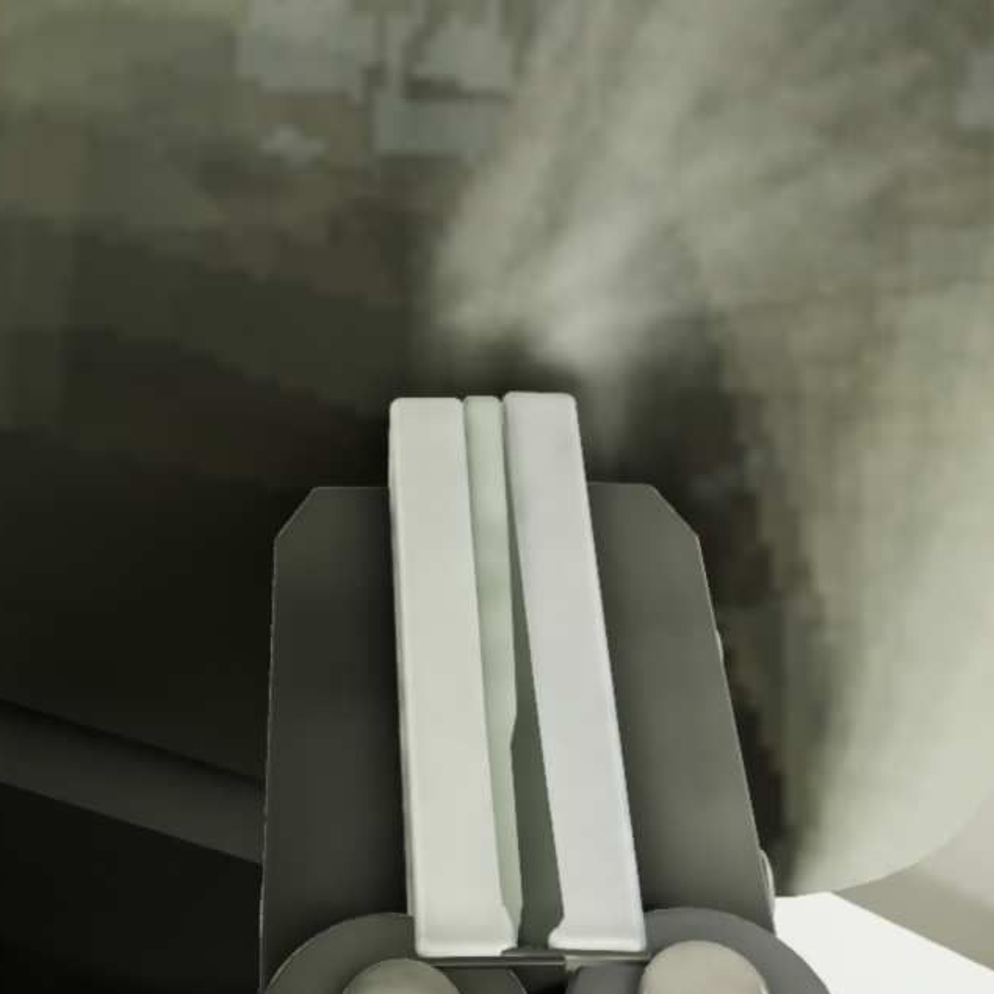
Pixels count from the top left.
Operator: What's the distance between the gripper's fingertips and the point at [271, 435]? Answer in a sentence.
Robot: The point at [271, 435] sits 0.016m from the gripper's fingertips.
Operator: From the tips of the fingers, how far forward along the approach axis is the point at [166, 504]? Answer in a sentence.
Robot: In the gripper's forward direction, the gap from the tips to the point at [166, 504] measures 0.011m.
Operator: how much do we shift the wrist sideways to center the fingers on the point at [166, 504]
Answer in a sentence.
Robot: I need to move sideways to line up with the point at [166, 504], and the move is 0.023m to the left.
